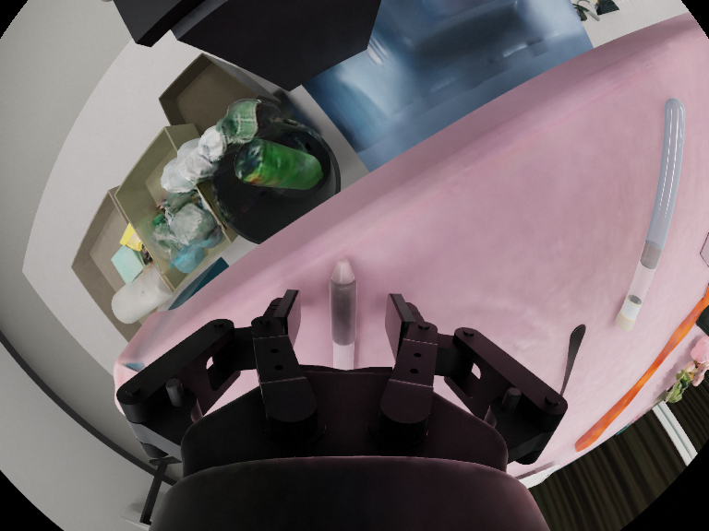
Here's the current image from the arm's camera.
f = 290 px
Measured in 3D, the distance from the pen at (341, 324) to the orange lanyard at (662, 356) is 18.9 inches.
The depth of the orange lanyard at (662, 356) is 9.4 inches.
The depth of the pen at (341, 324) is 6.4 inches.
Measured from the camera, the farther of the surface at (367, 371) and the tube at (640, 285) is the tube at (640, 285).
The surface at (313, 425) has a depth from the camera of 2.3 inches.
